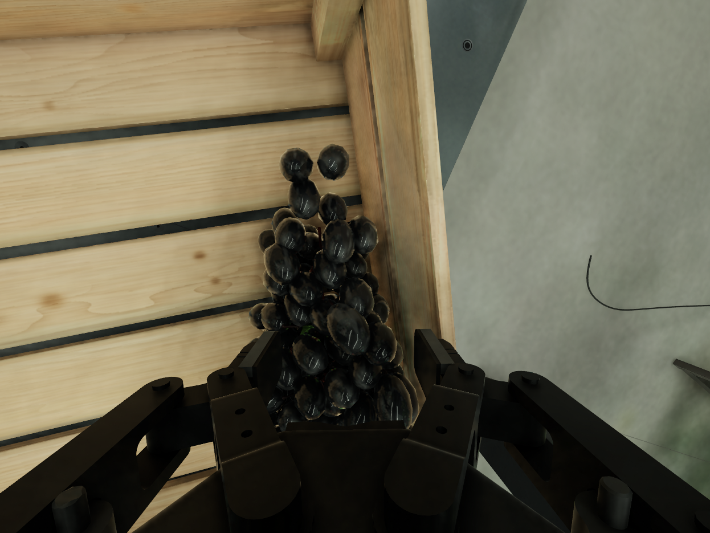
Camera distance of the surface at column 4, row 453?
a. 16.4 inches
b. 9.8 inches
b
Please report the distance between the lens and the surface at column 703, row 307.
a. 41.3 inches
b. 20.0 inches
a
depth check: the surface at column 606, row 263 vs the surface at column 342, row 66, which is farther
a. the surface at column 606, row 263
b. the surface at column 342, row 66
a
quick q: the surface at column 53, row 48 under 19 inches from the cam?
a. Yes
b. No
a
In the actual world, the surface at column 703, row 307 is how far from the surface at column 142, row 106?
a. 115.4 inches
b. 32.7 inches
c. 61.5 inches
c
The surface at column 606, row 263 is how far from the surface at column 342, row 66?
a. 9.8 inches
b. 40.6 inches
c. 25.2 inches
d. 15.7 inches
b
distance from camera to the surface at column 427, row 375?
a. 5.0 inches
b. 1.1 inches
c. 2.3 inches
a
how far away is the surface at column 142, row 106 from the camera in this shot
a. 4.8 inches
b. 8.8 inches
b
